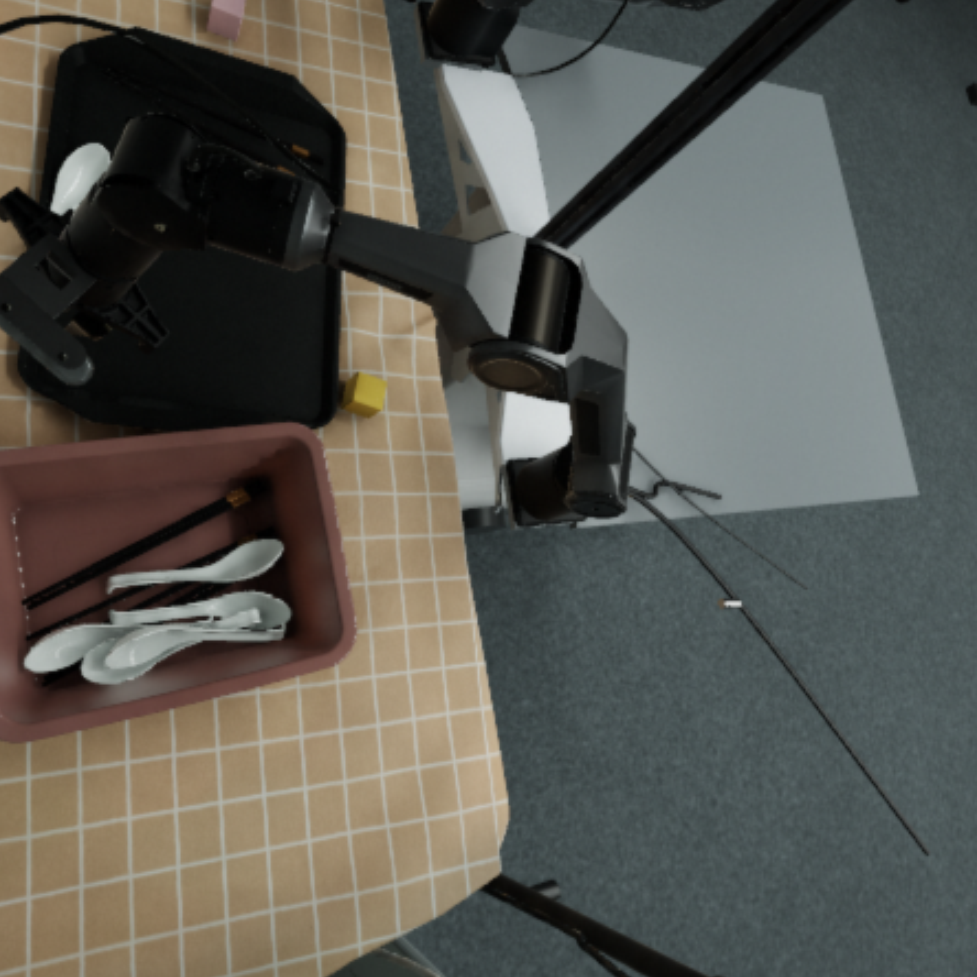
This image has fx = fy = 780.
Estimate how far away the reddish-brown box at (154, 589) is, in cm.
64.9
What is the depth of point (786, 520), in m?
2.122
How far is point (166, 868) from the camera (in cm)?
68.2
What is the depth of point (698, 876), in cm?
177.3
